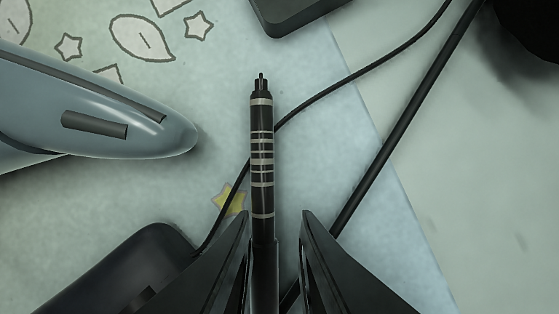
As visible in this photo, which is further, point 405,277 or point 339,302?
point 405,277

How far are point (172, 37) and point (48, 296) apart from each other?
0.173 m

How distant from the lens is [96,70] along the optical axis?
12.3 cm

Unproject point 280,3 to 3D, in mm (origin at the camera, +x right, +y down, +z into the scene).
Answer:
(1, -78, 105)

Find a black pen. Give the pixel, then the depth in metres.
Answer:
(261, 252), 0.102 metres

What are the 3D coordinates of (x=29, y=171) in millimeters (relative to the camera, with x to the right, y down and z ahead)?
(-152, 9, 124)

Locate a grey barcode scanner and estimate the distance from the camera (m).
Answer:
(67, 112), 0.076 m

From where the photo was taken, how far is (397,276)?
116mm

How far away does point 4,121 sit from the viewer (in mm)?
77

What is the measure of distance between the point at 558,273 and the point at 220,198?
0.195 metres

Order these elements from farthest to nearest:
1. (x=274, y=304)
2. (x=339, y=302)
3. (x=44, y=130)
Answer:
(x=274, y=304), (x=44, y=130), (x=339, y=302)

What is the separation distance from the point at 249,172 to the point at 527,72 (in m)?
0.168

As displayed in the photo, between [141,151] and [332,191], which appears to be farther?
[332,191]

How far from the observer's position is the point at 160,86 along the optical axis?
12.2 centimetres

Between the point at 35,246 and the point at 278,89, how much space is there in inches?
6.86

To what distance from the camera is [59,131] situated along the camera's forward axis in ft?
0.255

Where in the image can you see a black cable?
(379,158)

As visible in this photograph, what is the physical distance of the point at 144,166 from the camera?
0.122 meters

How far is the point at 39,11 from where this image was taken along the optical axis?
125 mm

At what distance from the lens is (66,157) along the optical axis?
4.86 inches
